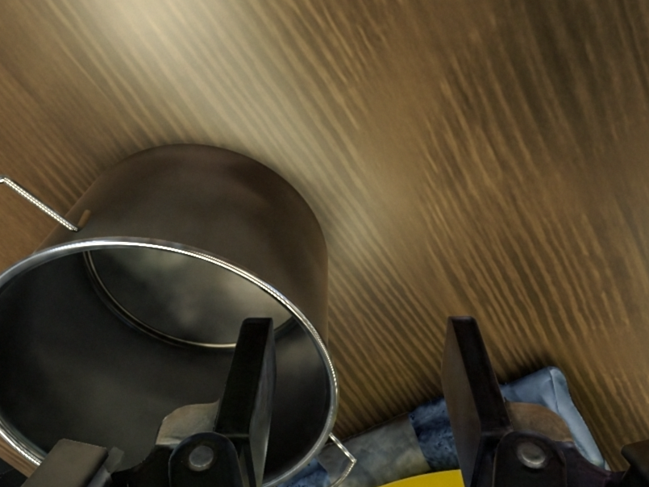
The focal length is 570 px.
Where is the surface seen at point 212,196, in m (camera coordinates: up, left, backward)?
(0.013, 0.030, -0.156)

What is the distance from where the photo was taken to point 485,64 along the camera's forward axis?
0.572 feet

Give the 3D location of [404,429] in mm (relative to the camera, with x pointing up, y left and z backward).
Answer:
(-79, -34, -241)

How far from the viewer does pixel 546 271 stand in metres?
0.212

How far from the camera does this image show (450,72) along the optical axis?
17.6 cm

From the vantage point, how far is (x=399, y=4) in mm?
166

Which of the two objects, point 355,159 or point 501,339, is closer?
point 355,159

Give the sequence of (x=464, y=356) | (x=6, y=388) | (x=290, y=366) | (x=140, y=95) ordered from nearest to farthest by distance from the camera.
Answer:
(x=464, y=356) → (x=6, y=388) → (x=140, y=95) → (x=290, y=366)

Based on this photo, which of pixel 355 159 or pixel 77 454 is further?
pixel 355 159

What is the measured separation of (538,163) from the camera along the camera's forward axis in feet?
0.624

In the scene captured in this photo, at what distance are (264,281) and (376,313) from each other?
0.099m

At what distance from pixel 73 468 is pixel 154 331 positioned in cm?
13.4

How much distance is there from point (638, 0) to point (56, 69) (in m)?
0.172

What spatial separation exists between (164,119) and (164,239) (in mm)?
65

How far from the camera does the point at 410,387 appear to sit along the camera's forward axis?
242 mm

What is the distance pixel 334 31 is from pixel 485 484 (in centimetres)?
12.8

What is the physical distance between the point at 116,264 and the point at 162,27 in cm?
8.6

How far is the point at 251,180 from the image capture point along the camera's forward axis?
17.4 cm

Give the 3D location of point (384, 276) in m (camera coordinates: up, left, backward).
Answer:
(-0.012, -0.023, -0.214)

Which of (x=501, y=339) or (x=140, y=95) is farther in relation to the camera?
(x=501, y=339)

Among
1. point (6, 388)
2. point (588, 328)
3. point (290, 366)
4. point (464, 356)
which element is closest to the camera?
point (464, 356)

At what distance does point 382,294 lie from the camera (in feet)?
0.715

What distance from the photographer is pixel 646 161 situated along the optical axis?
0.622 feet
